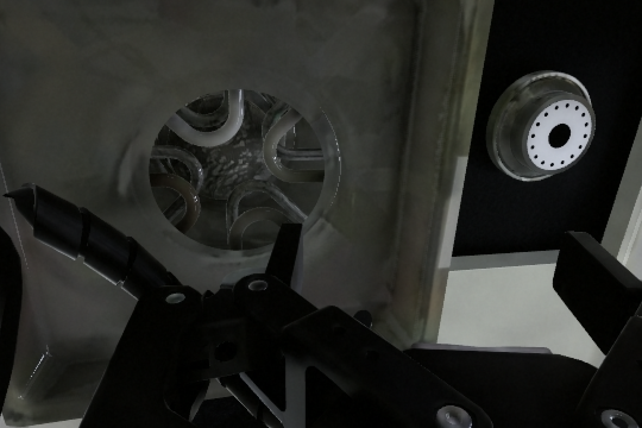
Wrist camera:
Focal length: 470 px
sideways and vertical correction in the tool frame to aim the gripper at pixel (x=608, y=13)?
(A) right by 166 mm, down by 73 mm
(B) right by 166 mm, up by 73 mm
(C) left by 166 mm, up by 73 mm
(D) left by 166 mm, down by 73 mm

B

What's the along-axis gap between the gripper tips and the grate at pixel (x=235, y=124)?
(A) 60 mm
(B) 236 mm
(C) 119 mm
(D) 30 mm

A

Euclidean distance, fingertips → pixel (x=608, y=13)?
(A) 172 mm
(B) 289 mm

B

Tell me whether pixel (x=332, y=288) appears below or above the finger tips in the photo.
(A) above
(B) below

B

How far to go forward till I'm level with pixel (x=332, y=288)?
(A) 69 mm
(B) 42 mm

A

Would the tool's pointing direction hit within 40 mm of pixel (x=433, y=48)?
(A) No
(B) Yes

A

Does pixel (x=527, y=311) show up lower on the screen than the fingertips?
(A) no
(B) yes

B

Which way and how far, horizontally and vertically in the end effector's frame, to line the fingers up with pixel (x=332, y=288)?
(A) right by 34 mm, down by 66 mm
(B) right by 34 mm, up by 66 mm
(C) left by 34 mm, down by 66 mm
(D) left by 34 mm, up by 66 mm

C

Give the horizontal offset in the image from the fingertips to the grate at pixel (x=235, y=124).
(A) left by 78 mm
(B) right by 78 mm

A

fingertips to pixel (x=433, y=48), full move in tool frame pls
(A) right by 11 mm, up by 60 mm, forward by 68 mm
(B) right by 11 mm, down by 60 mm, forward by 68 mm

A

